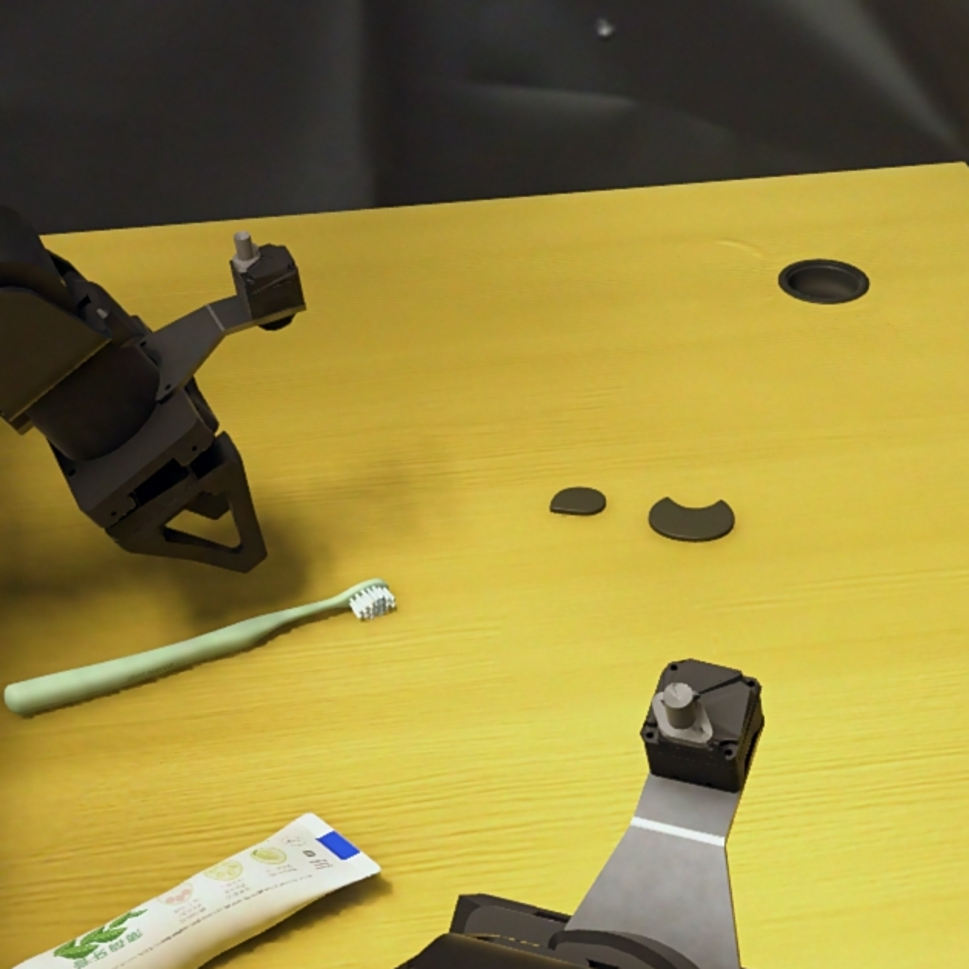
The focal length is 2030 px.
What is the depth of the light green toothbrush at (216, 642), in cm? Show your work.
Physical size ~ 18.7 cm
Opposite edges: (6, 703), (391, 593)
Size in pixels = sqrt((391 - 6)**2 + (703 - 593)**2) = 400 px
Distance = focal length * physical size / size in pixels = 2030 * 18.7 / 400 = 94.9 cm
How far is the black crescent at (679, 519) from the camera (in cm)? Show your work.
Physical size ~ 4.5 cm
Opposite edges: (647, 518), (735, 523)
Size in pixels = sqrt((735 - 647)**2 + (523 - 518)**2) = 88 px
Distance = focal length * physical size / size in pixels = 2030 * 4.5 / 88 = 103.8 cm
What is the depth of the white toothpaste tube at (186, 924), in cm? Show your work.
Physical size ~ 3.2 cm
Opposite edges: (168, 890), (205, 961)
Size in pixels = sqrt((205 - 168)**2 + (961 - 890)**2) = 80 px
Distance = focal length * physical size / size in pixels = 2030 * 3.2 / 80 = 81.2 cm
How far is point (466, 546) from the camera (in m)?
1.04
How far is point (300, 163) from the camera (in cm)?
165.4
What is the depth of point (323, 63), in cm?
160.9
